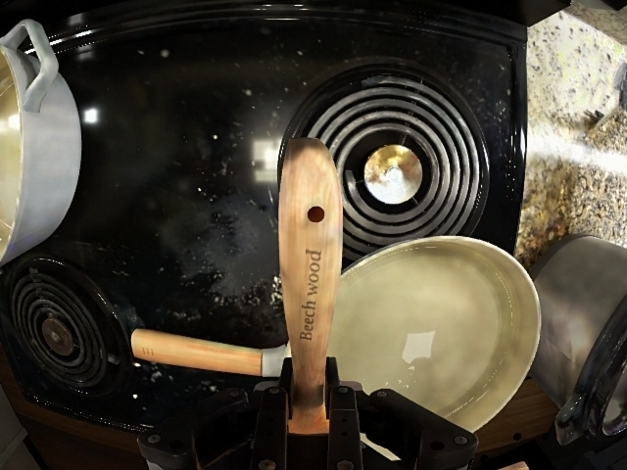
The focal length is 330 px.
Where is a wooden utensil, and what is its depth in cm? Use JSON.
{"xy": [307, 286], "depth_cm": 11.5}
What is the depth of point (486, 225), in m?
0.33
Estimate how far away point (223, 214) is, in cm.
31.6
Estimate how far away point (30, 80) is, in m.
0.18
